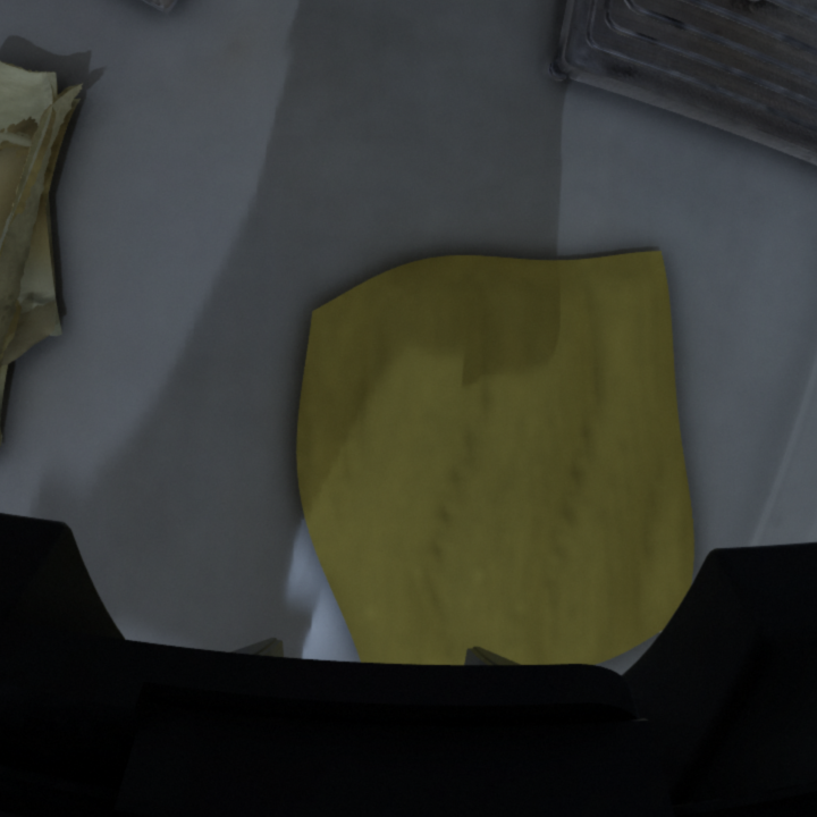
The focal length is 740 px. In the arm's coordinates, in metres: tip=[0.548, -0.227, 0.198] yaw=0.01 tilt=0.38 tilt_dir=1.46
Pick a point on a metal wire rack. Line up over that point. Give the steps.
Metal wire rack: pixel (653, 13)
Where the gripper would land: (364, 514)
Offset right in the picture ~ 0.076 m
Offset up in the picture ~ 0.164 m
Picture right, in the arm's axes = (cos(yaw), sin(yaw)) = (cos(0.01), sin(0.01)) = (1.000, 0.010)
Picture up, in the arm's axes = (-sin(yaw), cos(yaw)) = (-0.010, 1.000)
Move = offset right * picture right + offset up * picture up = 0.076 * (1.000, 0.010) + 0.164 * (-0.010, 1.000) = (0.074, 0.165) m
New position = tip + move = (0.548, -0.227) + (0.074, 0.165) = (0.622, -0.062) m
Length of the move = sqrt(0.074**2 + 0.165**2) = 0.181 m
Lined up before the move (within 0.02 m)? 0.181 >= 0.02, so no
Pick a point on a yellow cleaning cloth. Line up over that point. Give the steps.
Yellow cleaning cloth: pixel (478, 524)
Where the gripper would land: (364, 514)
Offset right in the picture ~ 0.040 m
Offset up in the picture ~ 0.001 m
Picture right, in the arm's axes = (cos(yaw), sin(yaw)) = (cos(0.01), sin(0.01)) = (1.000, 0.010)
Picture up, in the arm's axes = (-sin(yaw), cos(yaw)) = (-0.010, 1.000)
Move = offset right * picture right + offset up * picture up = 0.040 * (1.000, 0.010) + 0.001 * (-0.010, 1.000) = (0.040, 0.001) m
New position = tip + move = (0.548, -0.227) + (0.040, 0.001) = (0.588, -0.226) m
Length of the move = sqrt(0.040**2 + 0.001**2) = 0.040 m
Lined up before the move (within 0.02 m)? 0.040 >= 0.02, so no
